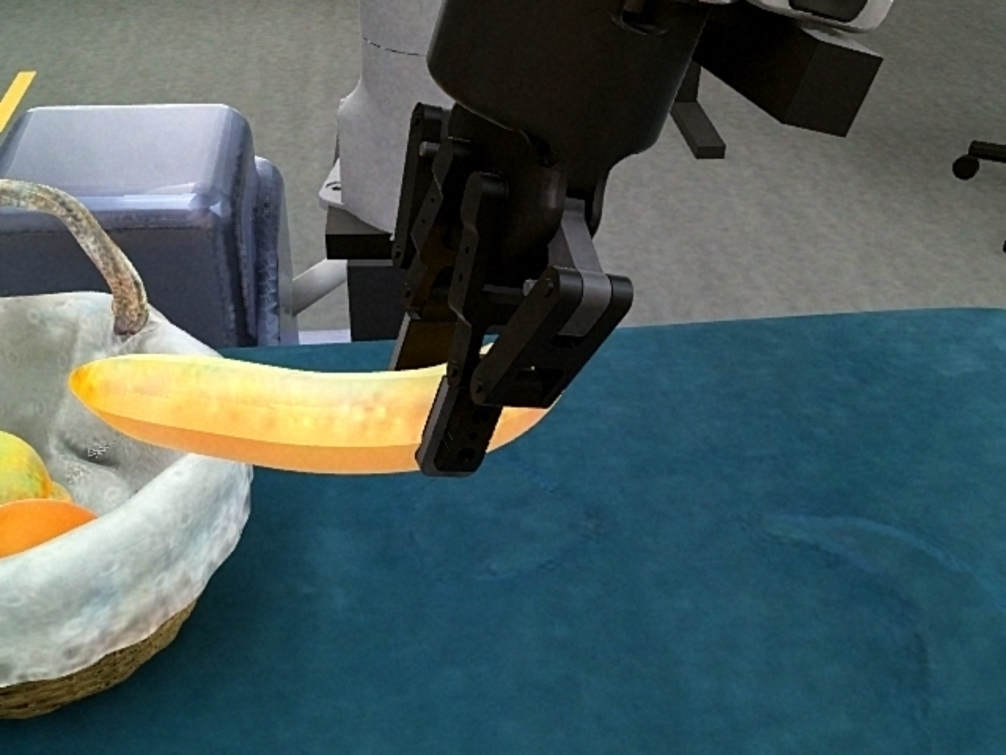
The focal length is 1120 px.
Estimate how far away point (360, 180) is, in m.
0.842
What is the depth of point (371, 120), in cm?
81.3
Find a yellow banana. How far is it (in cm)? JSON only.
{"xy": [365, 406], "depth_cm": 37.7}
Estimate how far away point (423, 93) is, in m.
0.782
